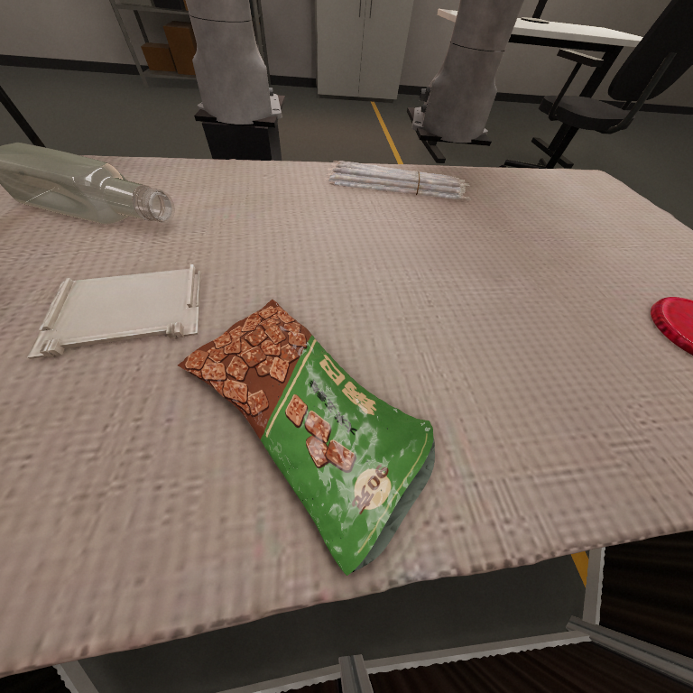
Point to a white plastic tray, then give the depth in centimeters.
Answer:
(124,318), 25.8 centimeters

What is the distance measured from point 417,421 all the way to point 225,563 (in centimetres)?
16.2

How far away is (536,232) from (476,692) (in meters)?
0.79

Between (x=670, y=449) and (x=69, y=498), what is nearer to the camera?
(x=69, y=498)

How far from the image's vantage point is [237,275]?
308 mm

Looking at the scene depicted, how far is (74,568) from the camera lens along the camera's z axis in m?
0.16

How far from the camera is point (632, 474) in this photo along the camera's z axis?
0.21 metres

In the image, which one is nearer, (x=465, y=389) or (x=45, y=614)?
(x=45, y=614)

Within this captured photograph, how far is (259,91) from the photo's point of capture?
0.55 metres

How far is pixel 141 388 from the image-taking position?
223 mm

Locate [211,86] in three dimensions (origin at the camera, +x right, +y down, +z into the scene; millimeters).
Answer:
(-275, -531, 530)

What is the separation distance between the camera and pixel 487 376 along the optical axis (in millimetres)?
255

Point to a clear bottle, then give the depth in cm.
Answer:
(90, 179), 30.0 cm

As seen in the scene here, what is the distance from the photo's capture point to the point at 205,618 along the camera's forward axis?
0.15 metres

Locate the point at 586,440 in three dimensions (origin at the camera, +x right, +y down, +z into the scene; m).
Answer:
(0.209, 0.082, 0.226)

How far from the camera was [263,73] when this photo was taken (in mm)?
538

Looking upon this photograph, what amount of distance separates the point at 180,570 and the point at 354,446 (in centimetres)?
13.0

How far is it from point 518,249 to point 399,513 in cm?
39.1

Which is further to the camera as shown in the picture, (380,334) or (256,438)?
(380,334)
